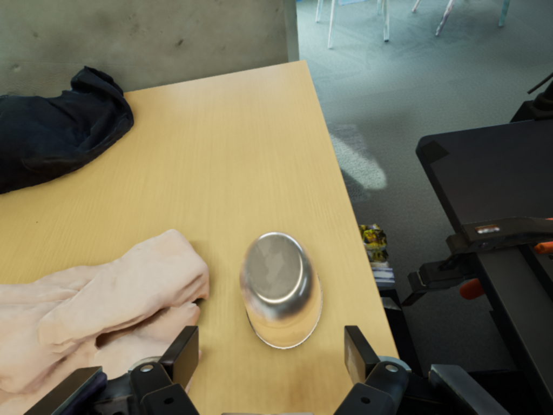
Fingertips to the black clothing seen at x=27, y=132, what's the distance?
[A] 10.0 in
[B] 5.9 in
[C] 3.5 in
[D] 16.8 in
[D]
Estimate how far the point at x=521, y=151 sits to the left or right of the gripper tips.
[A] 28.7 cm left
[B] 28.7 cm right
[B]
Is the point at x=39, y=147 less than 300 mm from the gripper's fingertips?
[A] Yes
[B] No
[B]
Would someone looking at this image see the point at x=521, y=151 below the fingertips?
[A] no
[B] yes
[A]
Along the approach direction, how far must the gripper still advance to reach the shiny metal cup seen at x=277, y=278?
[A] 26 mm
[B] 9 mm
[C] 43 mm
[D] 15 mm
[C]
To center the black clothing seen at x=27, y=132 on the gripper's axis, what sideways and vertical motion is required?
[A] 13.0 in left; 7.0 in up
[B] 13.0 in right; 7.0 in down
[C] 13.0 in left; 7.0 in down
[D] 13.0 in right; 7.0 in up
[A]
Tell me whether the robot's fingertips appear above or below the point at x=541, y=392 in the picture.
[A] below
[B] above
[B]
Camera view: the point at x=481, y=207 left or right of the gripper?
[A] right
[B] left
[A]
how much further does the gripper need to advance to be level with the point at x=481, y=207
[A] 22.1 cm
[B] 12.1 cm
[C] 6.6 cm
[B]
